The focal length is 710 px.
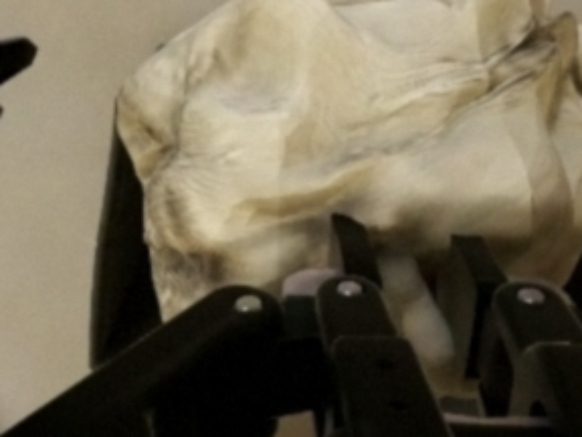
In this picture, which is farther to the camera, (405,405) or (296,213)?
(296,213)

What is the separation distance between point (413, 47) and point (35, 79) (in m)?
0.316

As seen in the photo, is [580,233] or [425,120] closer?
[425,120]

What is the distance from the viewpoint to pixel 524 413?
0.108 m

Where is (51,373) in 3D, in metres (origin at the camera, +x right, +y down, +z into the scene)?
(-0.177, 0.114, 0.517)

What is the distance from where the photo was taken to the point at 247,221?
168 millimetres

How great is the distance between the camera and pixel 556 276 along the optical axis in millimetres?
216

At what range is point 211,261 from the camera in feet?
0.602

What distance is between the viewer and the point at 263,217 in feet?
0.550

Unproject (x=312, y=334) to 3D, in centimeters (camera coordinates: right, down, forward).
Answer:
(0.4, 2.0, 12.3)

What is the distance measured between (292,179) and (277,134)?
0.42 inches

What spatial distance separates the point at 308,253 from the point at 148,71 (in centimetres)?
7.0

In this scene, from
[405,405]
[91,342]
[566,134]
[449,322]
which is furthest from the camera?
[91,342]

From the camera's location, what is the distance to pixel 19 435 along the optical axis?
0.088 metres

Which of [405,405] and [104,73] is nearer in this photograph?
[405,405]

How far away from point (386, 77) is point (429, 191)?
31 millimetres

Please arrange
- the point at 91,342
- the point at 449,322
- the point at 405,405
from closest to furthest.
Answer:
1. the point at 405,405
2. the point at 449,322
3. the point at 91,342

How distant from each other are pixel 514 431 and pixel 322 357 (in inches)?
1.43

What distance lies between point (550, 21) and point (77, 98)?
1.044 ft

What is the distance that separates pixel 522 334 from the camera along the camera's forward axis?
0.116m

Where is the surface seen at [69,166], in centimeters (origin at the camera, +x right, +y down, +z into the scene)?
(-14.3, -3.3, 44.8)

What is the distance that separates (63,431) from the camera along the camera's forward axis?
0.089m

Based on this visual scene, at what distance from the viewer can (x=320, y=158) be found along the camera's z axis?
0.557 feet
